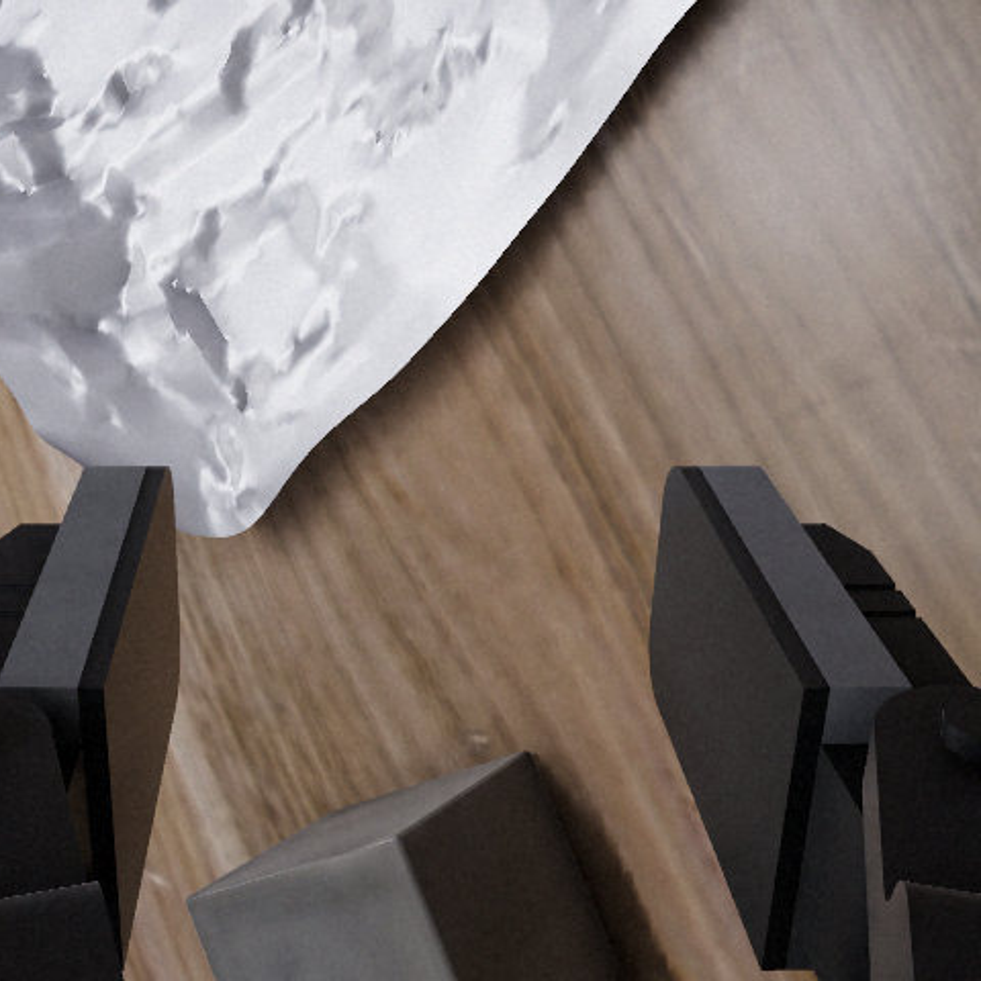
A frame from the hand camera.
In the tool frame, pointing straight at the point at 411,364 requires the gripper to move down.
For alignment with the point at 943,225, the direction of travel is right.
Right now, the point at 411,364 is 18.5 centimeters from the gripper tips.
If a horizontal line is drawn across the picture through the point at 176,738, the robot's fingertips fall above it.
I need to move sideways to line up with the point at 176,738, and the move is 4.3 centimeters to the left.
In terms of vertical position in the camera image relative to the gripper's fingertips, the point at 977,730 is further down.
